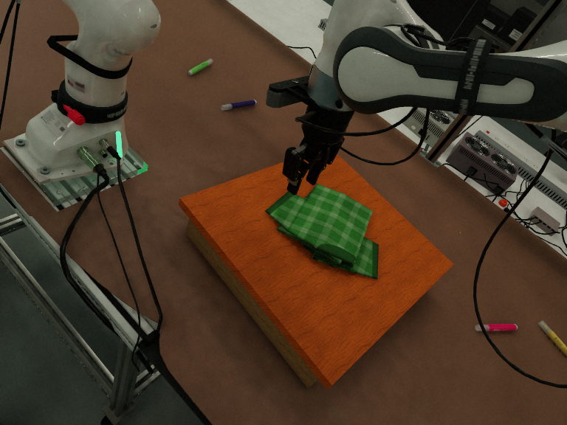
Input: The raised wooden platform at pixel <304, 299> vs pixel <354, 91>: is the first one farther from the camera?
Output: Yes.
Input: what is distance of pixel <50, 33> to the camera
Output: 116.9 cm.
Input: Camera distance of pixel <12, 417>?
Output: 116.1 cm.
